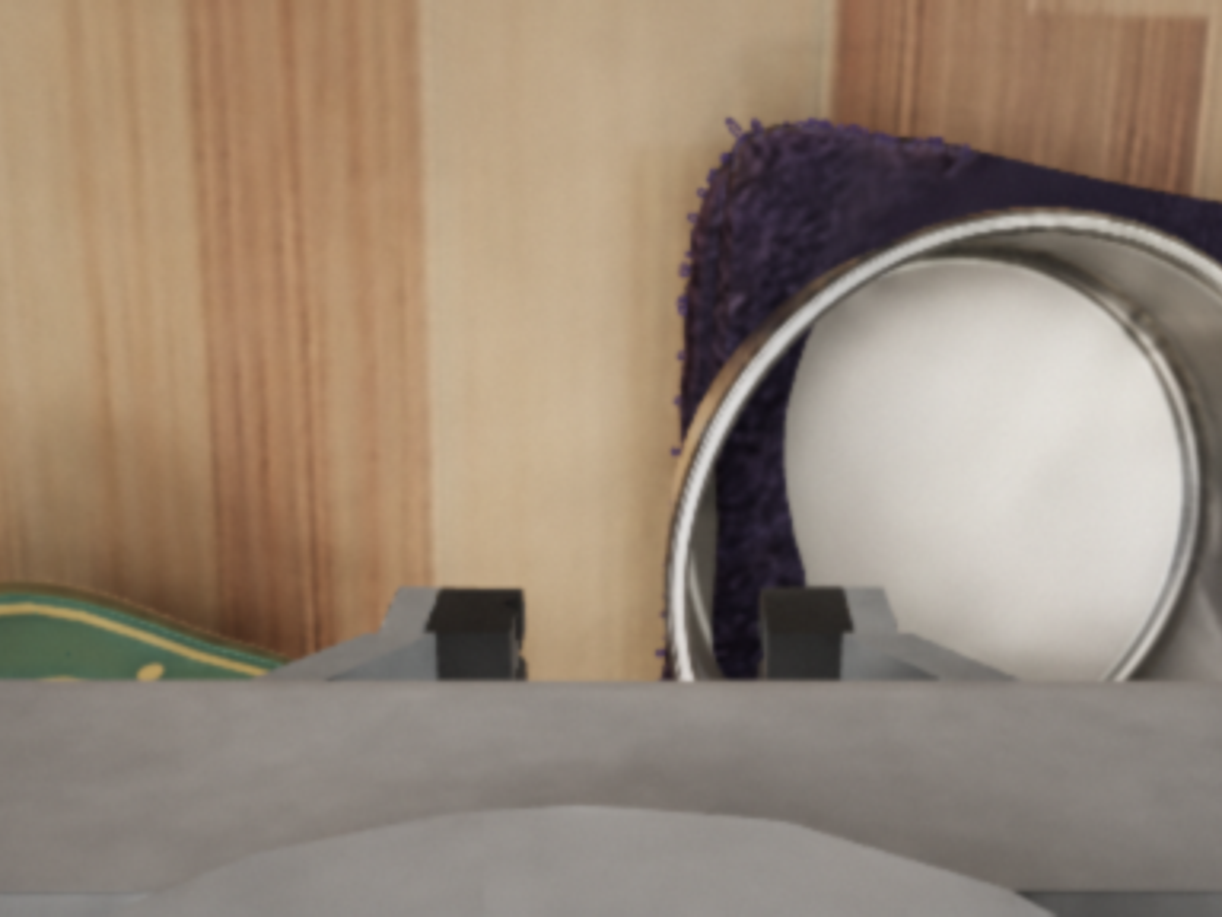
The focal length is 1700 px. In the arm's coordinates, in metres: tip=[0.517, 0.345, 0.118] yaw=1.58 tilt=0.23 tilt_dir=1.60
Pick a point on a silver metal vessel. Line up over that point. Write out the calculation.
Silver metal vessel: at (1054, 418)
Where the gripper would land: (570, 515)
Gap right in the image ≈ 0.072 m
Gap up in the image ≈ 0.012 m
Image right, in the arm's axes = (cos(yaw), sin(yaw)) = (cos(1.58), sin(1.58)) = (-0.009, 1.000)
Image up, in the arm's axes = (-sin(yaw), cos(yaw)) = (-1.000, -0.009)
Move = gap right × image right + gap up × image up = 0.072 × (-0.009, 1.000) + 0.012 × (-1.000, -0.009) = (-0.013, 0.072) m
Goal = tip + move = (0.517, 0.345) + (-0.013, 0.072) = (0.504, 0.417) m
Distance to move = √((-0.013)² + 0.072²) = 0.073 m
Lined up to begin with (within 0.02 m)? 0.073 ≥ 0.02, so no
